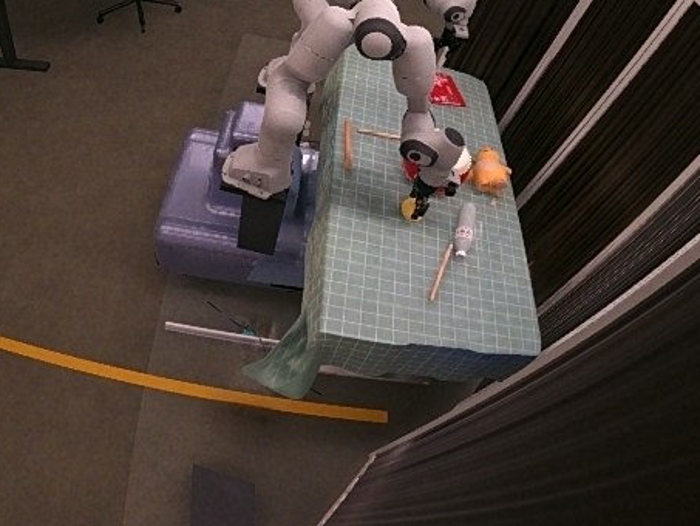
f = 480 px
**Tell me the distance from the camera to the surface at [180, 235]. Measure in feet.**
5.6 feet

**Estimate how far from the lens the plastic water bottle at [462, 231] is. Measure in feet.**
5.1 feet

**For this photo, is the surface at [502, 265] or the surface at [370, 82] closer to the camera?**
The surface at [502, 265]

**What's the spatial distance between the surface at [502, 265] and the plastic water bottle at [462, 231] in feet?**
0.6 feet

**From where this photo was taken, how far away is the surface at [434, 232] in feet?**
5.2 feet

